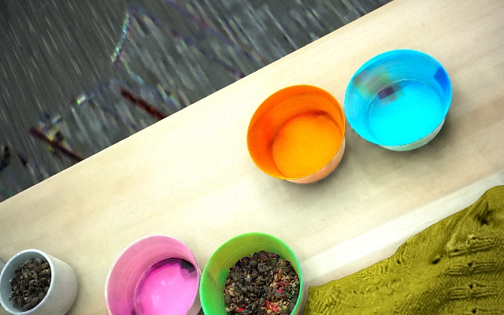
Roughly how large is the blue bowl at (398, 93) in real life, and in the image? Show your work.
Physical size: about 11.4 cm
Endpoints: (351, 78), (445, 117)
Apparent size = sqrt((445 - 351)^2 + (117 - 78)^2) = 102 px
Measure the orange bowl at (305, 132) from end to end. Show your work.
Physical size: about 11.5 cm
Endpoints: (247, 131), (344, 135)
Apparent size = sqrt((344 - 247)^2 + (135 - 131)^2) = 97 px
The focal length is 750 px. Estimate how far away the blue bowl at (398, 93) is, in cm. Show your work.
Distance from the camera = focal length * physical size / apparent size = 750 * 11.4 / 102 = 83.8 cm
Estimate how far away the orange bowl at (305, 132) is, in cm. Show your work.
Distance from the camera = focal length * physical size / apparent size = 750 * 11.5 / 97 = 88.9 cm
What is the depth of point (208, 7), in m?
2.305
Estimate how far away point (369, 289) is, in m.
0.768
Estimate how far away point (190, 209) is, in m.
0.924
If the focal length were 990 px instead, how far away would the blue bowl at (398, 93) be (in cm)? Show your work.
Distance from the camera = focal length * physical size / apparent size = 990 * 11.4 / 102 = 110.6 cm
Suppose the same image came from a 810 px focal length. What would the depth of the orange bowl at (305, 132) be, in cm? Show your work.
Distance from the camera = focal length * physical size / apparent size = 810 * 11.5 / 97 = 96.0 cm
